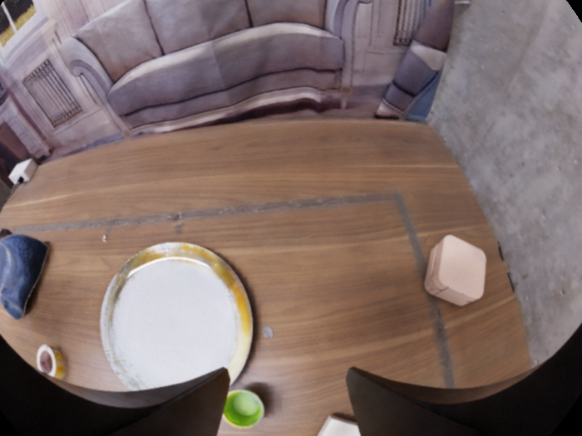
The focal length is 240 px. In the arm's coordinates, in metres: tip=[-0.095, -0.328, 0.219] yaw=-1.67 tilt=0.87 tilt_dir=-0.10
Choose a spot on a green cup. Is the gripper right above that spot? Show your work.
Green cup: at (239, 415)
Spot straight below the gripper: (286, 359)
Offset right in the picture ≈ -0.064 m
Offset up in the picture ≈ -0.087 m
Picture right, in the arm's axes = (cos(yaw), sin(yaw)) = (cos(-1.67), sin(-1.67)) = (-0.099, -0.995)
Picture up, in the arm's axes = (-sin(yaw), cos(yaw)) = (0.995, -0.099)
Move = offset right × picture right + offset up × picture up = -0.064 × (-0.099, -0.995) + (-0.087) × (0.995, -0.099) = (-0.080, 0.072) m
New position = tip + move = (-0.095, -0.328) + (-0.080, 0.072) = (-0.175, -0.256) m
Distance to move = √((-0.080)² + 0.072²) = 0.108 m
Lined up (within 0.02 m)? 0.108 ≥ 0.02, so no
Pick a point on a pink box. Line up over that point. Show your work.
Pink box: at (448, 267)
Spot straight below the gripper: (286, 359)
Offset right in the picture ≈ 0.251 m
Offset up in the picture ≈ 0.107 m
Picture right, in the arm's axes = (cos(yaw), sin(yaw)) = (cos(-1.67), sin(-1.67)) = (-0.099, -0.995)
Picture up, in the arm's axes = (-sin(yaw), cos(yaw)) = (0.995, -0.099)
Move = offset right × picture right + offset up × picture up = 0.251 × (-0.099, -0.995) + 0.107 × (0.995, -0.099) = (0.082, -0.260) m
New position = tip + move = (-0.095, -0.328) + (0.082, -0.260) = (-0.013, -0.588) m
Distance to move = √(0.082² + (-0.260)²) = 0.273 m
Already lined up (within 0.02 m)? 0.273 ≥ 0.02, so no
